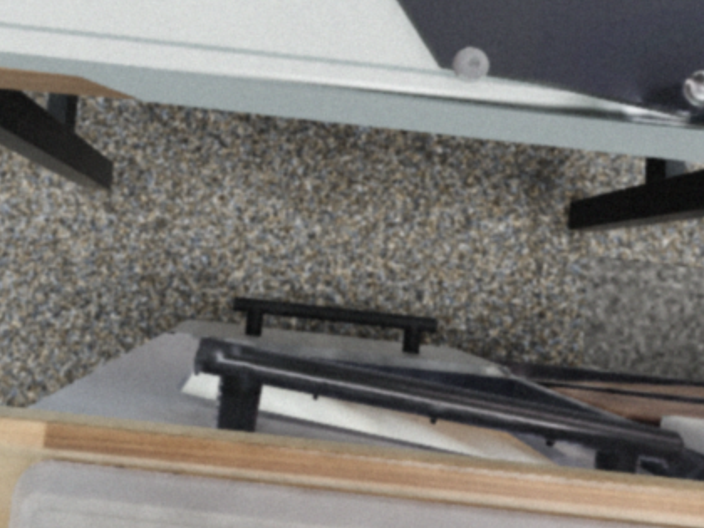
Seen from the camera, the black handle at x=258, y=307 lies at a depth of 56.9 cm.
In this photo, of pixel x=240, y=480 and pixel x=91, y=336, the one closer to the camera is pixel x=240, y=480.
The distance of pixel x=240, y=480 from pixel x=426, y=208 is about 59.1 cm.
The actual distance between pixel x=326, y=471 and the black handle at x=258, y=307 is close to 39.3 cm.
Between pixel x=123, y=118 and pixel x=91, y=336, the distance is 27.0 cm.
The Euclidean distance from pixel x=262, y=312 to pixel x=431, y=141 measures 32.1 cm.
